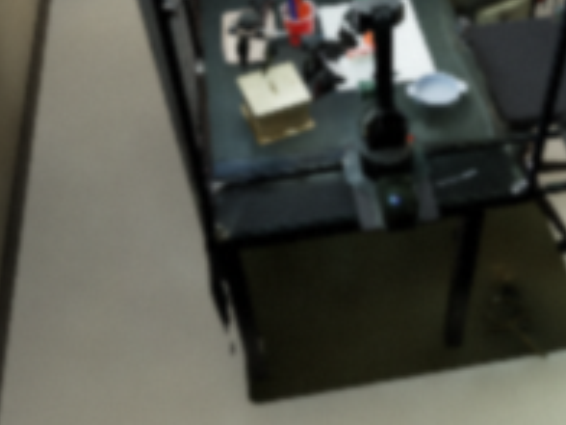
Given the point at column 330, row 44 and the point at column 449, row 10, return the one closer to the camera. Of the point at column 330, row 44 and the point at column 449, row 10, the lower depth value goes to the point at column 330, row 44.
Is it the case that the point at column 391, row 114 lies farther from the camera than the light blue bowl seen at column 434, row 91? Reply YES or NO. NO.
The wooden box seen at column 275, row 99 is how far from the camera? The camera is separated from the wooden box seen at column 275, row 99 by 1.94 meters.
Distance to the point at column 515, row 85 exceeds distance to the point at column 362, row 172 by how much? How much farther the point at column 515, row 85 is than the point at column 362, row 172 from the camera: 0.38 meters.
